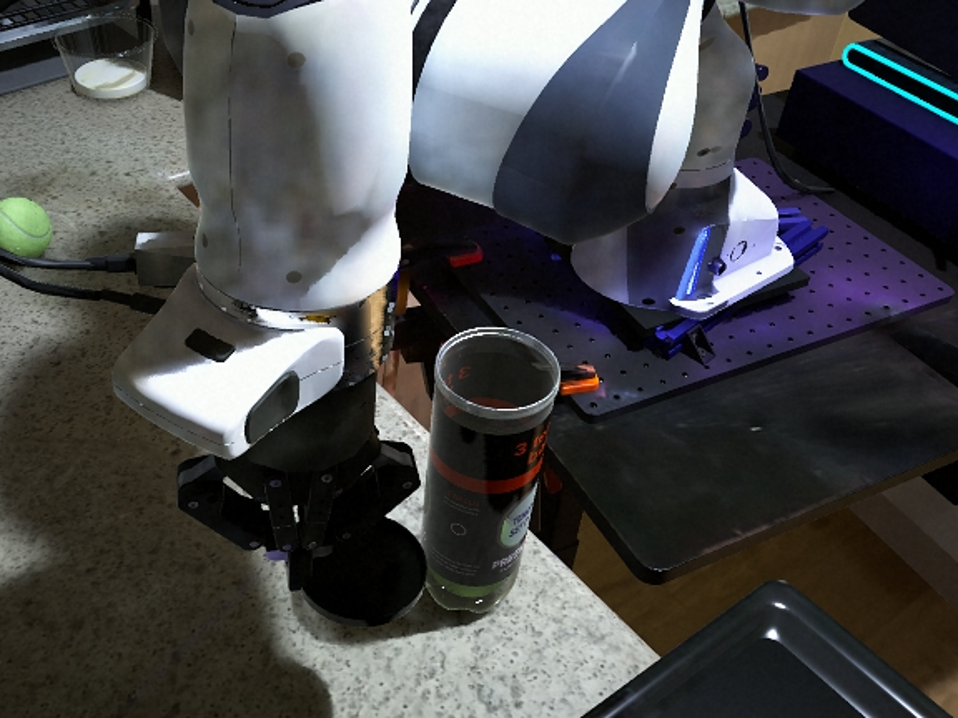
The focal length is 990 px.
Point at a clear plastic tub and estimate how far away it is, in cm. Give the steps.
Position in the image: (105, 62)
Opposite edges: (61, 57), (152, 57)
Size in pixels = 152 - 61 = 91 px
Physical size ≈ 11.3 cm
Depth = focal length × physical size / size in pixels = 990 × 11.3 / 91 = 122.9 cm
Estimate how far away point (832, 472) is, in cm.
83.7
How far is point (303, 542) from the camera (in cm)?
53.2
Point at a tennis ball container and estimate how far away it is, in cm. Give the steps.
Position in the image: (481, 565)
Opposite edges: (427, 465), (538, 474)
Size in pixels = √((538 - 427)² + (474 - 465)²) = 111 px
Physical size ≈ 7.1 cm
Depth = focal length × physical size / size in pixels = 990 × 7.1 / 111 = 63.3 cm
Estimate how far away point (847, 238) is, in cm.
108.8
